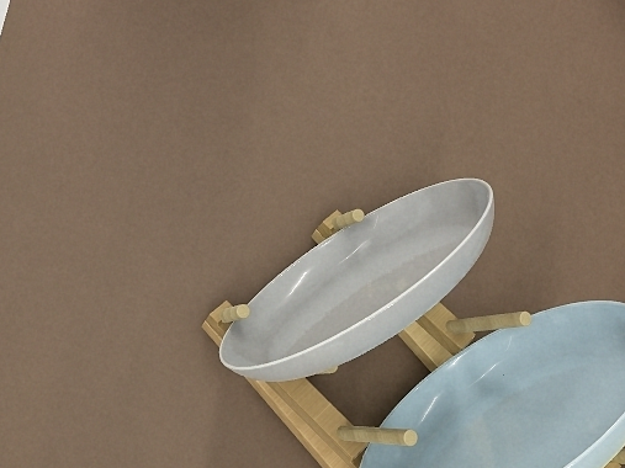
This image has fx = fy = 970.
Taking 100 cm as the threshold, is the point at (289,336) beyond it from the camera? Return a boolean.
False
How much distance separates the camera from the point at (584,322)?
I'd estimate 57.3 cm.
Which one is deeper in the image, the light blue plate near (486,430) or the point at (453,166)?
I think the point at (453,166).
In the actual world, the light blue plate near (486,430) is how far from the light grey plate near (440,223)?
That's roughly 12.8 cm.
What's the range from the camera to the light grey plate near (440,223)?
Around 60.1 cm.
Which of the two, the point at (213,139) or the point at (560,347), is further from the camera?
The point at (213,139) is the farther one.
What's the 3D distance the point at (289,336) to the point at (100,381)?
approx 12.1 cm
